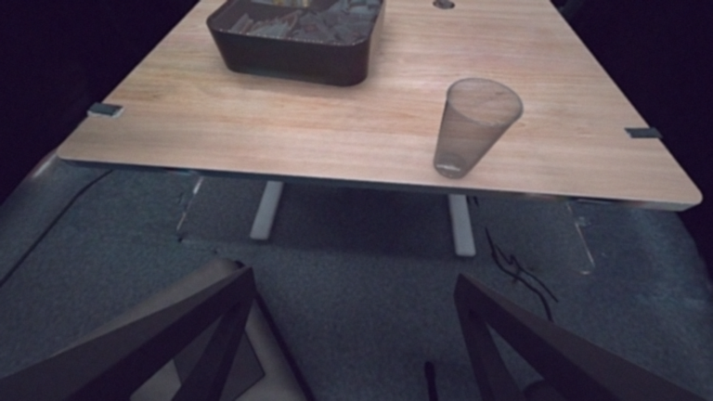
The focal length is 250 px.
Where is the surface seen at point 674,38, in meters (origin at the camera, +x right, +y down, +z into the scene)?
(1.359, -0.692, 1.072)

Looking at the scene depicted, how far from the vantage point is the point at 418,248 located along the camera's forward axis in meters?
0.908

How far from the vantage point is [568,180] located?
0.306 m

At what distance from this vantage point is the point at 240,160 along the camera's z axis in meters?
0.318

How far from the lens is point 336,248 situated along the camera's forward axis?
905 mm

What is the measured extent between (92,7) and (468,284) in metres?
1.833

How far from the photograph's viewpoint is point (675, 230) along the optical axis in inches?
37.72

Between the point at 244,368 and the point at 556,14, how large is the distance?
1030 mm

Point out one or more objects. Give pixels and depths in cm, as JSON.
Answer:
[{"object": "brown tea box", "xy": [246, 54], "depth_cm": 38.4}, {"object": "clear cup", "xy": [477, 111], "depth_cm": 28.0}]

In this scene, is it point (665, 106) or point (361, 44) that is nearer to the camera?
point (361, 44)

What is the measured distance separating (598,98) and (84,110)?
1.889m

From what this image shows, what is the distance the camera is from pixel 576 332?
768 mm

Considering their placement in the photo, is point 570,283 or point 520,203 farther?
point 520,203

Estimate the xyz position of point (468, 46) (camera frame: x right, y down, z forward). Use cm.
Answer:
(21.1, -28.9, 47.2)

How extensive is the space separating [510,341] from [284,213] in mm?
963

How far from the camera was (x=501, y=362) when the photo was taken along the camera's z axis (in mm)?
88

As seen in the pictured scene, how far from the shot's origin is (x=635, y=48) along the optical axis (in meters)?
1.266

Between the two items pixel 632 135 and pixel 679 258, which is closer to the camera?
pixel 632 135
